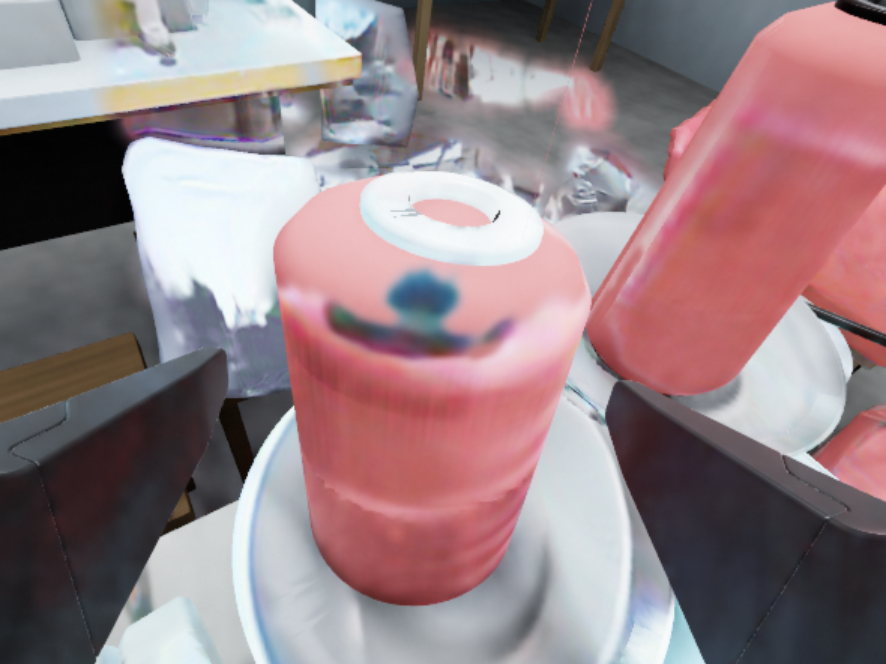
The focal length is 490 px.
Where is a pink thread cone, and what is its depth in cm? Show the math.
Location: (715, 223)
Edge pixels: (696, 132), (839, 243)
Size in pixels = √((839 - 696)² + (243 - 132)²) = 181 px
True size ≈ 5.6 cm
Depth = focal length · true size / size in pixels = 490 · 5.6 / 181 = 15.2 cm
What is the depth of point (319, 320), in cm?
8.0
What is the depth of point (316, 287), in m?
0.079
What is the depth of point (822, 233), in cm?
14.9
